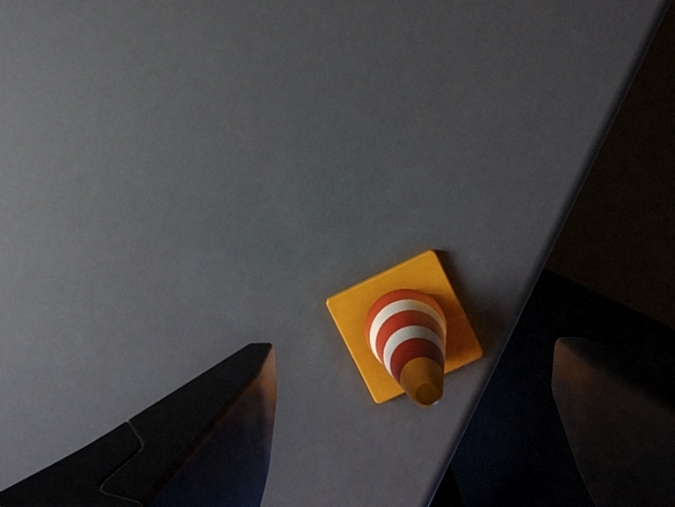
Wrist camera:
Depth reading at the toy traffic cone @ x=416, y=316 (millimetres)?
125
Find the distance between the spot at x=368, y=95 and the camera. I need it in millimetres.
137
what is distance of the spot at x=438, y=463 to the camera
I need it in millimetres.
149
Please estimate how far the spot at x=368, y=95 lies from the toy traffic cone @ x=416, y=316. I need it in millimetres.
51
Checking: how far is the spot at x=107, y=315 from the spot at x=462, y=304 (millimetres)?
85
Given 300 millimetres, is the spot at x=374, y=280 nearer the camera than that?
yes
